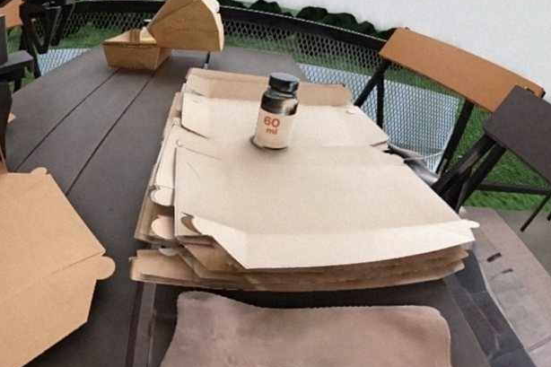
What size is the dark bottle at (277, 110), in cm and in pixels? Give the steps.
Physical size ~ 6.5 cm
Edge pixels: (269, 149), (282, 90)
Size in the image = sqrt((282 - 269)**2 + (149 - 90)**2) = 60 px
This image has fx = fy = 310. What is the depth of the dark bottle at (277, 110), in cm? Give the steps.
Distance from the camera = focal length * physical size / size in the image = 310 * 6.5 / 60 = 33.6 cm
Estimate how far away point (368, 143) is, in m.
0.39
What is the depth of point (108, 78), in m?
0.50
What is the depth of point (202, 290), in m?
0.19
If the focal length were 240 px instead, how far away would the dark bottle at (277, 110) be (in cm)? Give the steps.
Distance from the camera = focal length * physical size / size in the image = 240 * 6.5 / 60 = 26.0 cm
